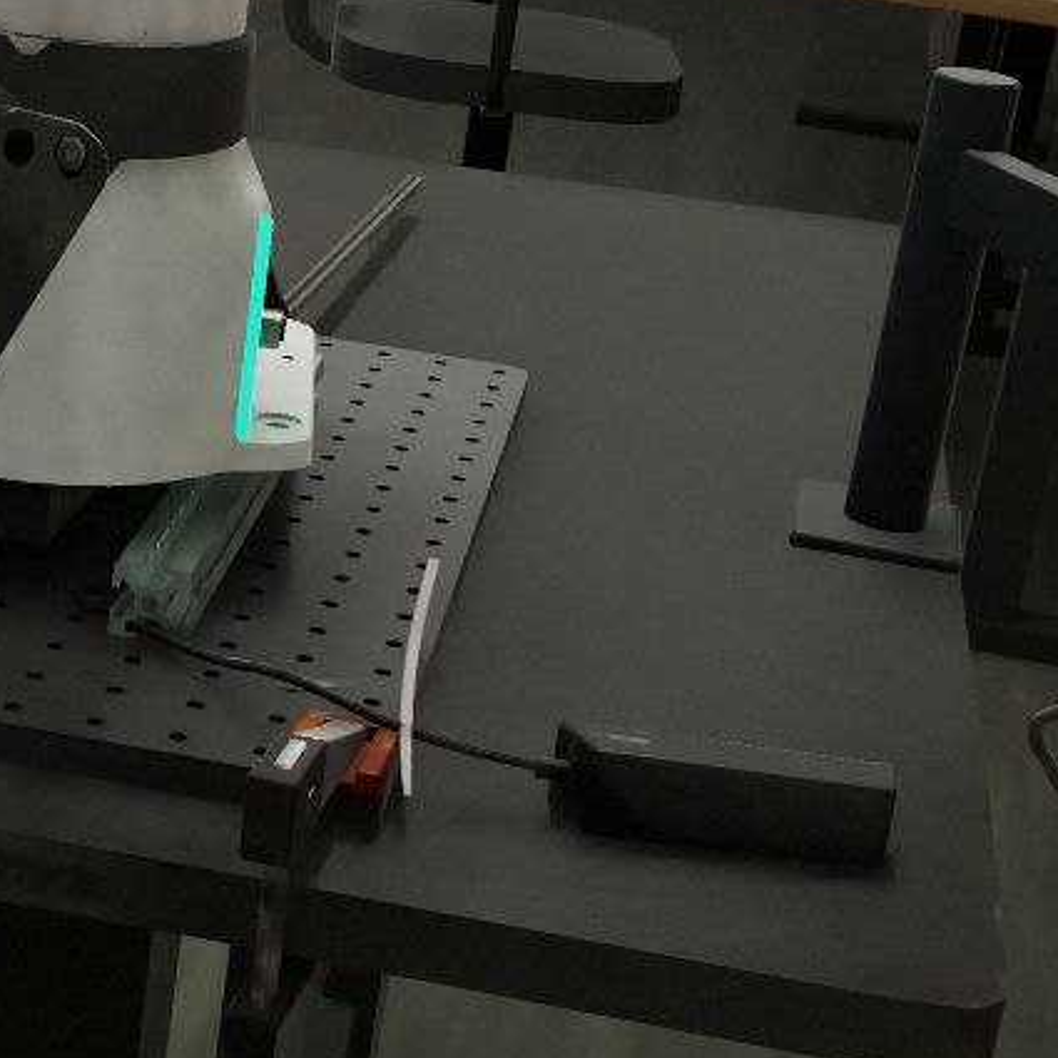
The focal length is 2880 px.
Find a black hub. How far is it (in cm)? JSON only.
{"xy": [611, 780], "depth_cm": 83.8}
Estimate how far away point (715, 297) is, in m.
1.45
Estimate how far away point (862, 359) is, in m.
1.37
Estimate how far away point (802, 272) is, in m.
1.52
